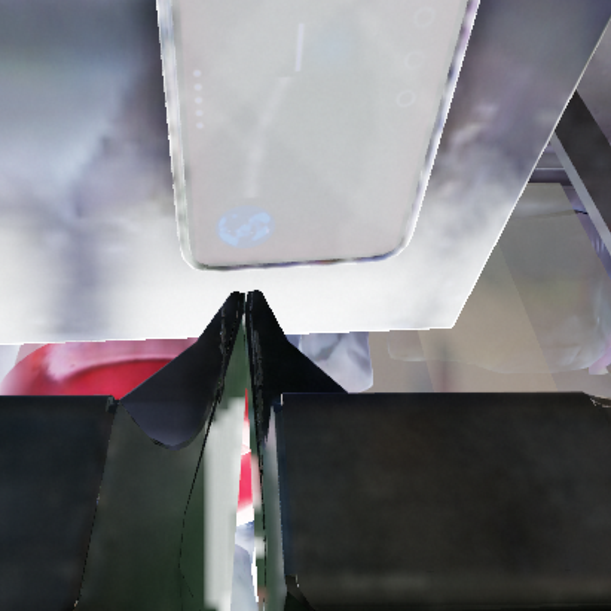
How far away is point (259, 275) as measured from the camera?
247 mm

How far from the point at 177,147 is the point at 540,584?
6.64 inches

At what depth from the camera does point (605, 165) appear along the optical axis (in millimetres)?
867

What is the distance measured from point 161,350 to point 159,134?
140 millimetres

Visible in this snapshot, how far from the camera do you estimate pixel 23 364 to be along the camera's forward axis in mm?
324

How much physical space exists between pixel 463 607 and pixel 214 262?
19.9 centimetres

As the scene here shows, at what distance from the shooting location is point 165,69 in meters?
0.164

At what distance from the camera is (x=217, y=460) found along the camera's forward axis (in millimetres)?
90

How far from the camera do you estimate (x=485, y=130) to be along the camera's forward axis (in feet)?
0.686

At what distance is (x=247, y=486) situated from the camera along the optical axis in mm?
396

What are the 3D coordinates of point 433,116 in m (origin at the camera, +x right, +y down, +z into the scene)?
(0.036, -0.054, 0.190)

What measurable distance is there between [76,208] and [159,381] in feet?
0.439

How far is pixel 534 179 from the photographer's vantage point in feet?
4.113

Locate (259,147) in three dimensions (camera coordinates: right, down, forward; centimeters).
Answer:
(-1.3, -4.5, 18.8)

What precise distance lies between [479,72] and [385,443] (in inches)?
7.12

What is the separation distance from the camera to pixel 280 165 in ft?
0.639

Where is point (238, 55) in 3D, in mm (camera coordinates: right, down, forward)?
(-17, -63, 165)
